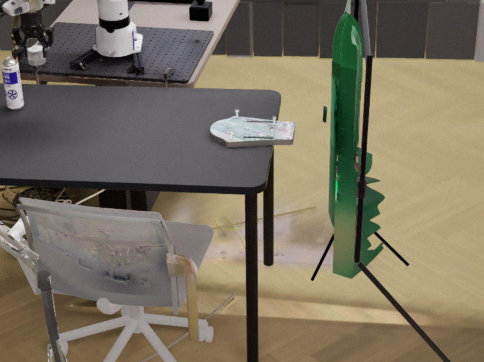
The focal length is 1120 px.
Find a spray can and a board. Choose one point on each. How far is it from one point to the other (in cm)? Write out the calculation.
Spray can: at (10, 78), depth ≈ 385.9 cm
Board: at (275, 132), depth ≈ 364.1 cm
Gap in the image plane ≈ 91.8 cm
Depth gap = 385.9 - 364.1 = 21.8 cm
Distance = √(gap in the image plane² + depth gap²) = √(91.8² + 21.8²) = 94.4 cm
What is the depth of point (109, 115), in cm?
385.2
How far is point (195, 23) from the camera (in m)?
4.50
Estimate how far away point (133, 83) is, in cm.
406.9
